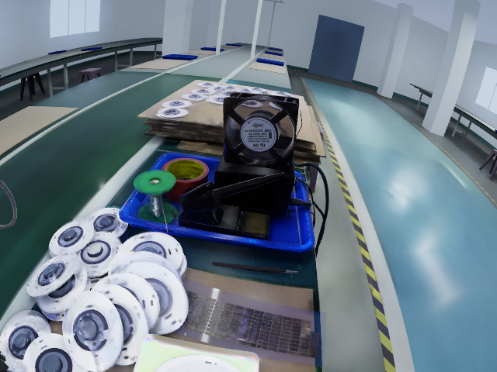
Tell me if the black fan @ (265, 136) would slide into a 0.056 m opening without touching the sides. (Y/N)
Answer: N
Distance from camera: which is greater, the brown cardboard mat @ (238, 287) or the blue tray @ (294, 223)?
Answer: The blue tray is further.
